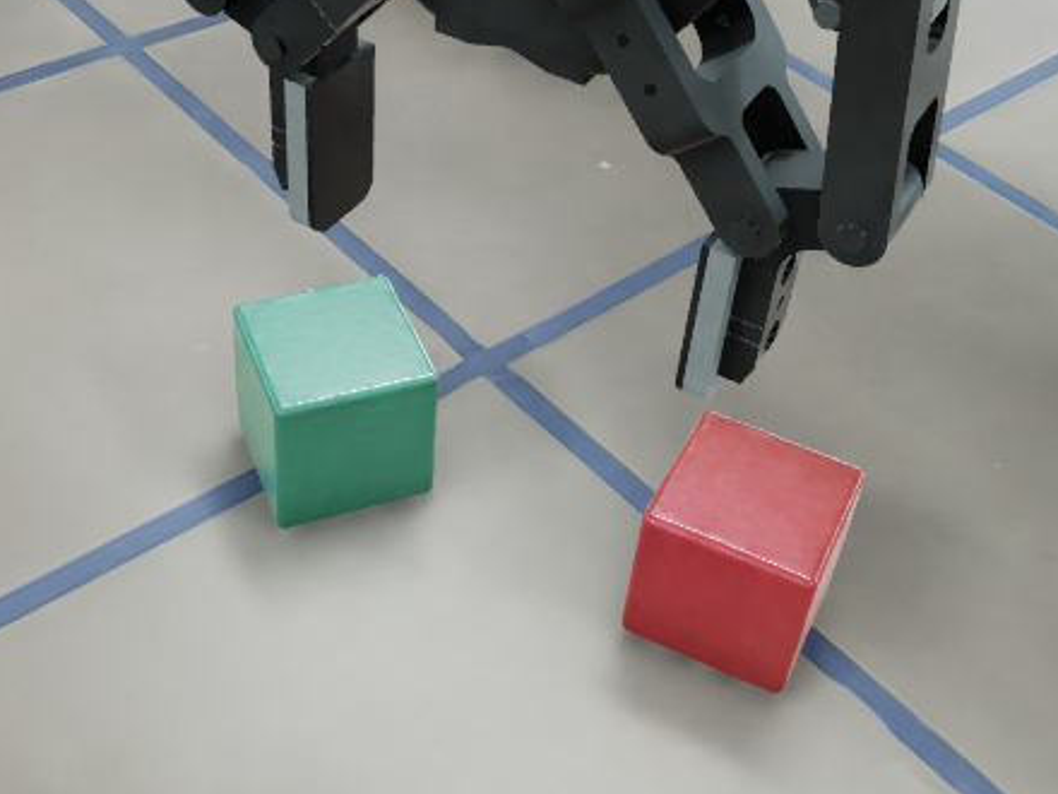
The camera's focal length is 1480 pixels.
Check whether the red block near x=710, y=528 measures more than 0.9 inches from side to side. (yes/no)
yes
